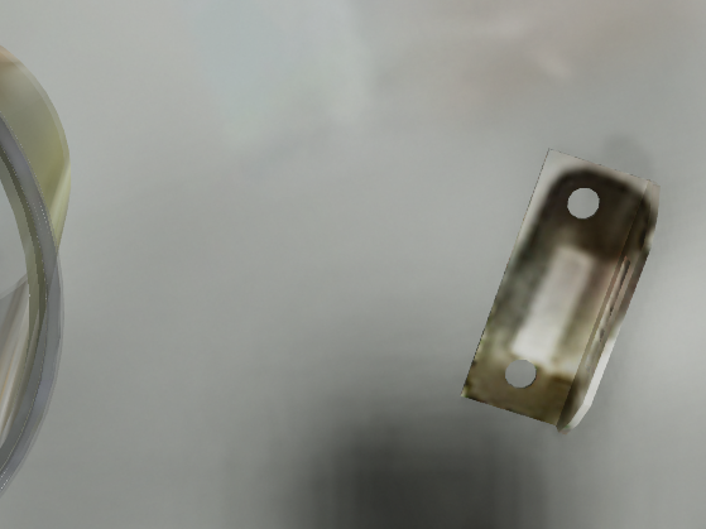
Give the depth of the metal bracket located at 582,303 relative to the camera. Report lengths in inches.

9.0 inches

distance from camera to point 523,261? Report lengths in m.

0.226 meters

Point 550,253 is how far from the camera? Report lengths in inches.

8.9 inches

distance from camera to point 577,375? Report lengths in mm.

228 millimeters

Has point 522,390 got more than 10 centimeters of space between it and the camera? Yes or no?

yes

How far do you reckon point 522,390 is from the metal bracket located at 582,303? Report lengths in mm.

16 millimeters

